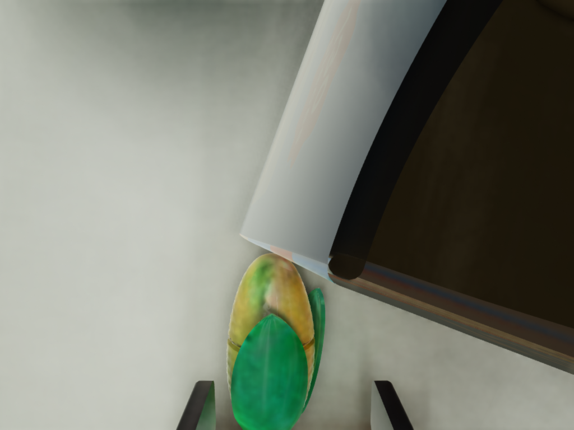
1. What's the fingertip-to-target distance if the target is the point at (472,64)? Reply in plain English.
Straight-line range from the fingertips to the point at (472,64): 20.0 centimetres.
2. Which way to the point at (33,108) from the tool tip, left or right? Use a full sentence.
In this image, the point at (33,108) sits on the gripper's left.
3. What's the planar correction from the current tool axis to the point at (286,67)? Use a full sentence.
The horizontal and vertical correction to target the point at (286,67) is 0.3 centimetres to the left and 14.2 centimetres up.
4. How far above or below the gripper's pointing line is the point at (33,108) in the wrist camera image? Use a full sentence.
In the end effector frame, the vertical misalignment between the approach axis and the point at (33,108) is 11.6 centimetres up.
